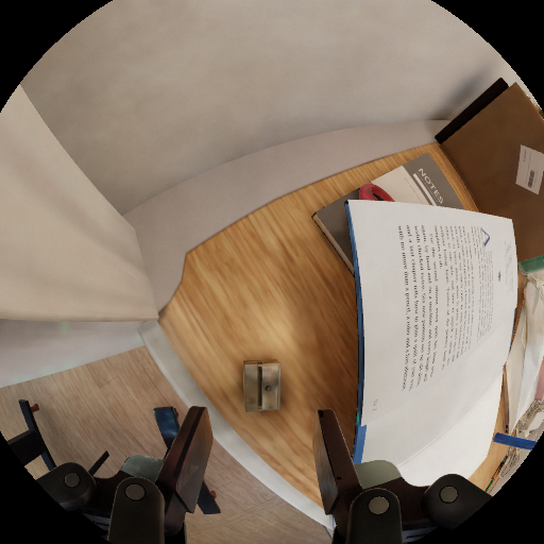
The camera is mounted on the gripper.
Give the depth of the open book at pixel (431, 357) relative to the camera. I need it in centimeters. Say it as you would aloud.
Eight centimetres
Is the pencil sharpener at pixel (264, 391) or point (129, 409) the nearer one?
The pencil sharpener at pixel (264, 391)
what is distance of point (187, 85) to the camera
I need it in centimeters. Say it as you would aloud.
Six centimetres
